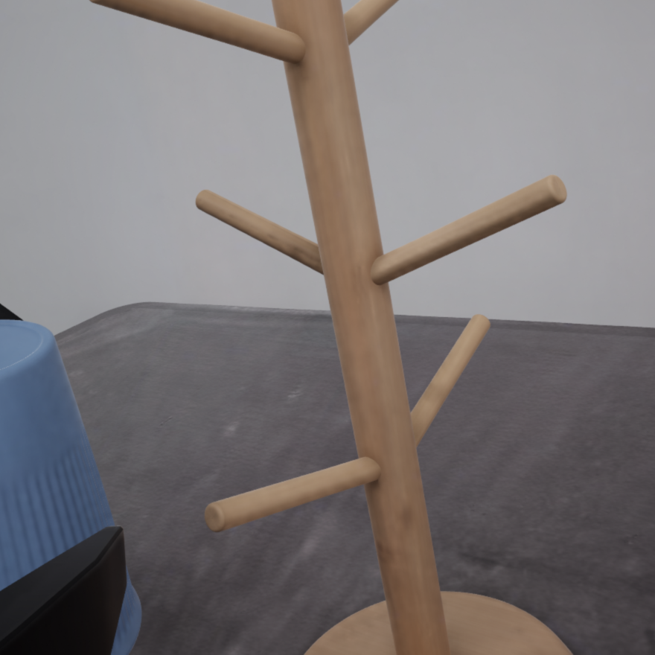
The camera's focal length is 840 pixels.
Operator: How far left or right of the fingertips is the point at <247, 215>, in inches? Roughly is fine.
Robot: left 2 in
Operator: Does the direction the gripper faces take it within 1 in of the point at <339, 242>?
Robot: yes
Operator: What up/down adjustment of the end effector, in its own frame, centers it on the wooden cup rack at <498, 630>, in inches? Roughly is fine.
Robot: down 8 in
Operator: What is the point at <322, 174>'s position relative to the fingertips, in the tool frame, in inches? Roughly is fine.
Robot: left 1 in, up 1 in and forward 8 in
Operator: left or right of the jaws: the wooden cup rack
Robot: right
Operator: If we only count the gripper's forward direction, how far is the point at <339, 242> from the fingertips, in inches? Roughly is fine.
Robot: roughly 8 in
